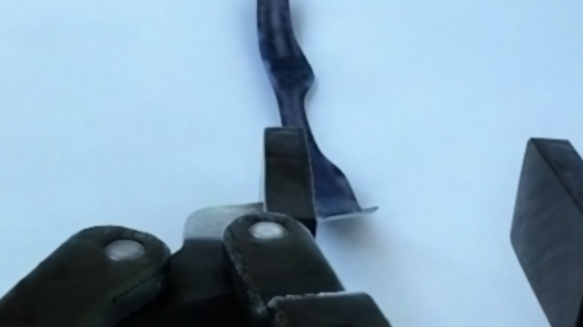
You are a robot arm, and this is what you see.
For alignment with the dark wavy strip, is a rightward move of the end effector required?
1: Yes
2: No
2
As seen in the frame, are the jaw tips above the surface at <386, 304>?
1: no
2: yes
2
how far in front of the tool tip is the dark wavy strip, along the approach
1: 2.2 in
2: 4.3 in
2
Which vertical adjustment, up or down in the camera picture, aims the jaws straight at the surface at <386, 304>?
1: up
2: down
2
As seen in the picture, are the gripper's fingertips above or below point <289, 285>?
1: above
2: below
1
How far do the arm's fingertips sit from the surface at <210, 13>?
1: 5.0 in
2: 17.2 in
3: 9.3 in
1
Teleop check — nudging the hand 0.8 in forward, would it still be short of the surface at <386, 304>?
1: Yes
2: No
1
